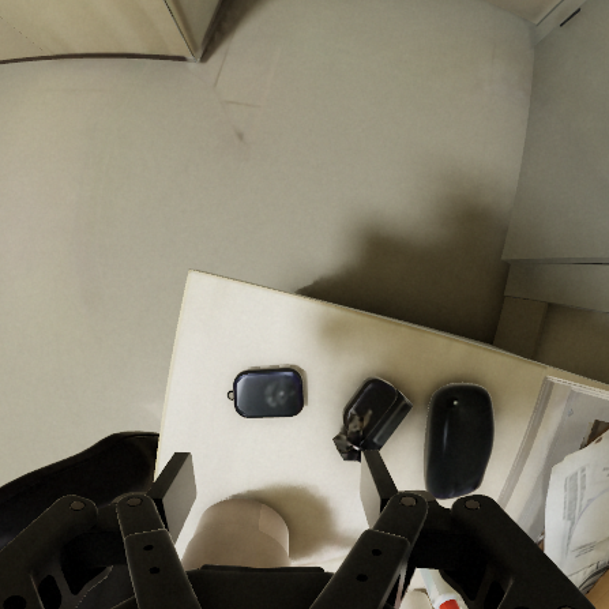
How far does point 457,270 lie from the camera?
1043 mm

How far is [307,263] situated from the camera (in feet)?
3.393

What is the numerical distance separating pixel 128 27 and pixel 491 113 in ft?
3.473

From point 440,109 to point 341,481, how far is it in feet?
3.530

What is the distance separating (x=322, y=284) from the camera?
1.039 m

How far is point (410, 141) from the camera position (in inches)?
39.92

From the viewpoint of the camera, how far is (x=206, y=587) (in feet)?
0.221

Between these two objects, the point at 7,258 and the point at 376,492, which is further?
the point at 7,258

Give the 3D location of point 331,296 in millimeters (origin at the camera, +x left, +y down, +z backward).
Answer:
(-73, -22, -1042)

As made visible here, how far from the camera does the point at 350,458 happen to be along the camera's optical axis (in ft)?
0.958

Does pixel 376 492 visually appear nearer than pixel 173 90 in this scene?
Yes

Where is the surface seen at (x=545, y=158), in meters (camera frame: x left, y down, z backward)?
(-0.661, -0.410, -0.879)

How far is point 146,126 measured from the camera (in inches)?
39.15

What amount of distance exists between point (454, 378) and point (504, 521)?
23.6cm

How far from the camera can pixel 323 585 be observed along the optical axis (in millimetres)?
70

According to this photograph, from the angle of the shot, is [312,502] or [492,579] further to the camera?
[312,502]

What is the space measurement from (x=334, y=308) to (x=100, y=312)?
0.959m
